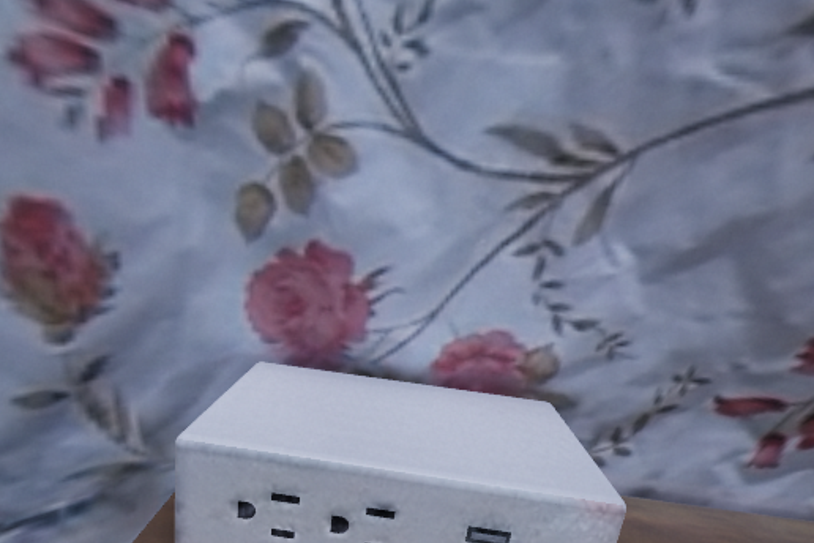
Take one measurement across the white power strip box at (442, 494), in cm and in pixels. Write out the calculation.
Physical size: about 13.7 cm
Edges: (175, 452), (622, 523)
Size in the image = sqrt((622 - 175)^2 + (523 - 452)^2) = 453 px
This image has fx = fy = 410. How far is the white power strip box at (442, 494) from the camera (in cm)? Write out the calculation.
Distance from the camera = focal length * physical size / size in the image = 410 * 13.7 / 453 = 12.4 cm
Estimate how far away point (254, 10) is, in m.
0.15
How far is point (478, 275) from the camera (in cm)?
17.9
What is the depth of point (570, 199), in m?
0.16
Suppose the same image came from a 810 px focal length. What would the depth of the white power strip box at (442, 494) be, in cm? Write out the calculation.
Distance from the camera = focal length * physical size / size in the image = 810 * 13.7 / 453 = 24.5 cm
